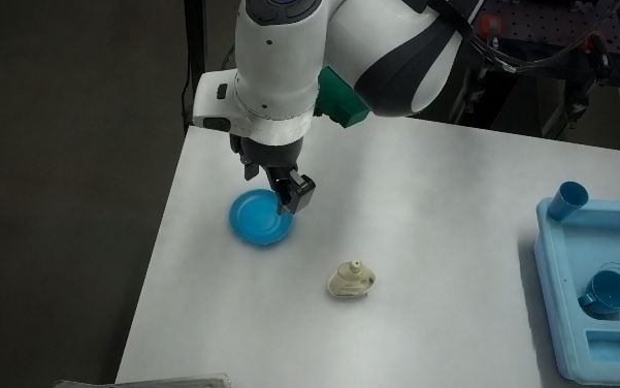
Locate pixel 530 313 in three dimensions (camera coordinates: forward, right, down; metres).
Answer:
(0.904, 0.330, 0.178)

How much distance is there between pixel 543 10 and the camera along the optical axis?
1068 millimetres

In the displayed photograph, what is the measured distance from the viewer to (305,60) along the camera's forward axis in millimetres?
553

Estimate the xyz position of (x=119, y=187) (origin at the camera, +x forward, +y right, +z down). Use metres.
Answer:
(1.701, -0.540, -0.019)

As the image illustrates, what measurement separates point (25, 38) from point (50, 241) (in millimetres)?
766

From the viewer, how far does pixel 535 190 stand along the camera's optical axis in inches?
40.21

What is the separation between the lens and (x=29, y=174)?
1.696 m

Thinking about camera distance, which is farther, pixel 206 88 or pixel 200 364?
pixel 200 364

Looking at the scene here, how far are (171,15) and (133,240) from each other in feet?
2.834

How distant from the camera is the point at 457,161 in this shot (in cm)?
103.8

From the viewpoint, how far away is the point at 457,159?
3.413 feet

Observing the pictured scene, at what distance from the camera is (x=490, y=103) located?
1294 millimetres

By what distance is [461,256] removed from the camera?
943 mm

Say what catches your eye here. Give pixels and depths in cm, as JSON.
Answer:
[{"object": "blue cup", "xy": [618, 292], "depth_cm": 87.0}]

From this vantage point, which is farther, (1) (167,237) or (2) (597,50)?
(2) (597,50)

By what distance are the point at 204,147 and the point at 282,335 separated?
0.347 meters

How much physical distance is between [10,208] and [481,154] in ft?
4.141

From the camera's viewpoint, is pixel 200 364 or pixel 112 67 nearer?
pixel 200 364
